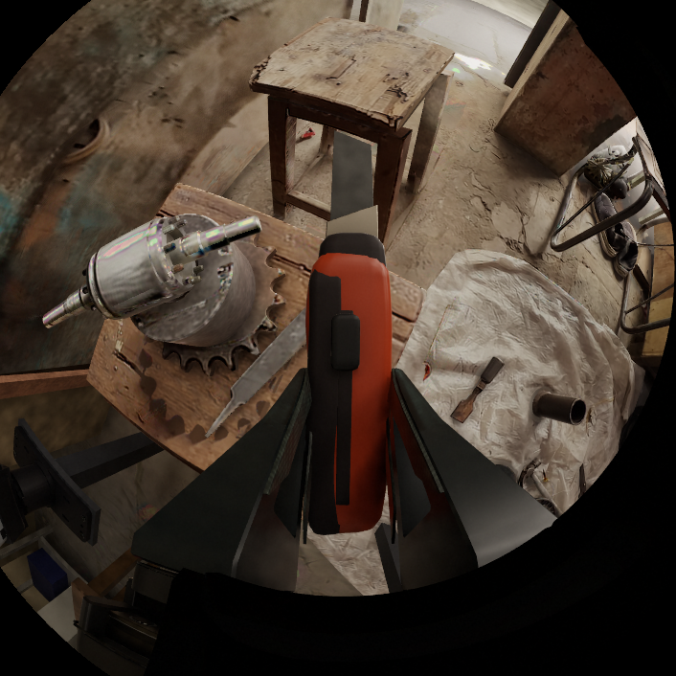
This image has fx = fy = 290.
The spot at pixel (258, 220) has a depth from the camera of 155 millimeters.
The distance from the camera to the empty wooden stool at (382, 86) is 288 millimeters.
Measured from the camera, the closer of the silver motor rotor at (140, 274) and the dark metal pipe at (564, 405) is the silver motor rotor.
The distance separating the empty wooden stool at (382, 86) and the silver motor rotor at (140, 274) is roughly 392 millimeters.
